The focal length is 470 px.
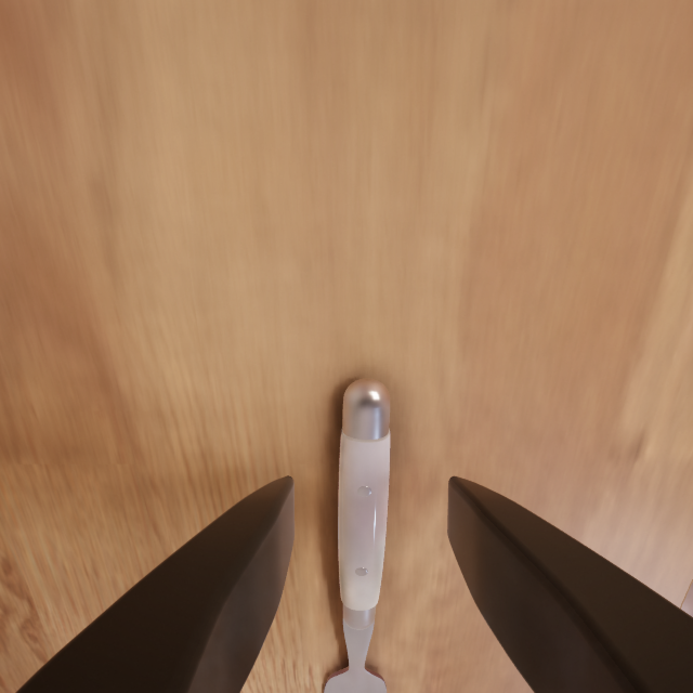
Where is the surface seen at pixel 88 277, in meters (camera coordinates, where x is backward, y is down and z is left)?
(-0.125, -0.018, 0.069)

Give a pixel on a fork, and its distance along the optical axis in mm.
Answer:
[363,420], 132 mm

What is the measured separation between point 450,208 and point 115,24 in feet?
0.28

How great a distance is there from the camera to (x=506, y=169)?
11.4 centimetres

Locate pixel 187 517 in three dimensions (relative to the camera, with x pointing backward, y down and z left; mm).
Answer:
(-160, 59, 54)

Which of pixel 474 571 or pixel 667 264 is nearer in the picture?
pixel 474 571

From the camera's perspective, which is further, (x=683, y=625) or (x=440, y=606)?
(x=440, y=606)

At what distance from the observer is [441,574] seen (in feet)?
0.56

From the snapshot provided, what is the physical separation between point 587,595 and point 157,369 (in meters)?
0.12

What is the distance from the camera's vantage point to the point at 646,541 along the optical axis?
16.6cm

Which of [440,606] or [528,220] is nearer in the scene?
[528,220]

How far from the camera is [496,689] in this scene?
0.20 m

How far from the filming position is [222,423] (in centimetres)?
14.5

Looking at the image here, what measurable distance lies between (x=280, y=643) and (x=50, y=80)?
0.20 m

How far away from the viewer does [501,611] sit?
84mm

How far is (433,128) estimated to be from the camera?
0.362 ft

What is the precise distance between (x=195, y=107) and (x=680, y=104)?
4.43 inches

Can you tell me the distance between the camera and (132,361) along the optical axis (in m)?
0.14
